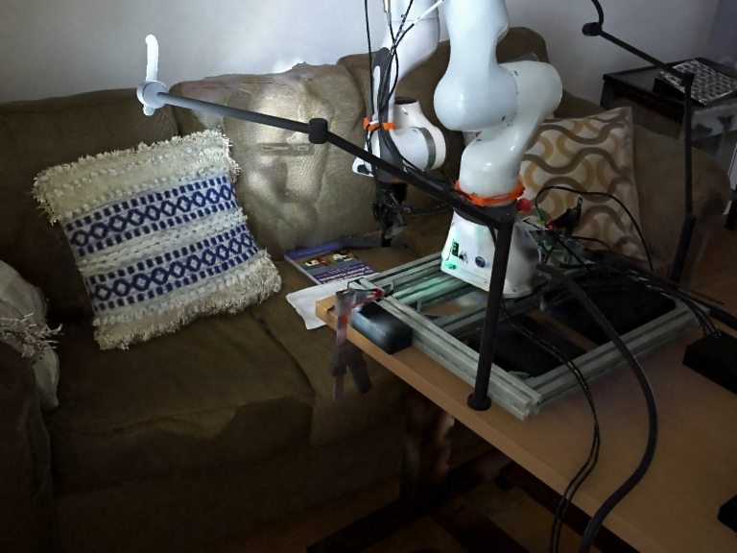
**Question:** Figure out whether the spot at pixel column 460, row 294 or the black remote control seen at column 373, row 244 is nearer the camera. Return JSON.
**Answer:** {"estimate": "spot at pixel column 460, row 294"}

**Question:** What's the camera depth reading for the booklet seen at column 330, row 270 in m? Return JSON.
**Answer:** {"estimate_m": 2.4}

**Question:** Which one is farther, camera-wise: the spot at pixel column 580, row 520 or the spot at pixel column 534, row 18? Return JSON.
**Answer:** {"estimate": "spot at pixel column 534, row 18"}

